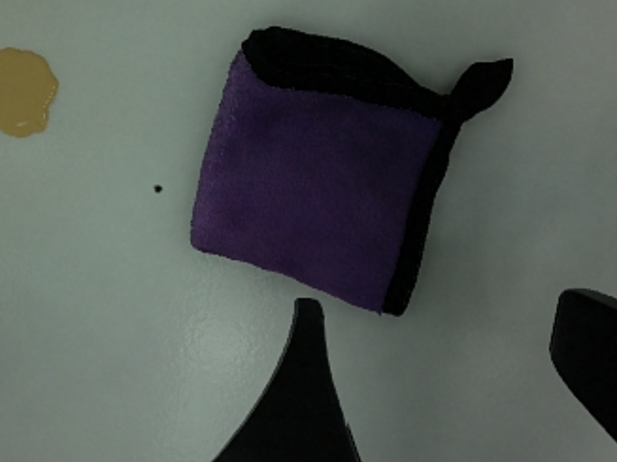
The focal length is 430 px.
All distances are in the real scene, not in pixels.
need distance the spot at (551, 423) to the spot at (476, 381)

4.5 cm.

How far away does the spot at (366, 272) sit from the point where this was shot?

21.1 cm.

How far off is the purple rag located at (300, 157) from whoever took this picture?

19.6 cm.

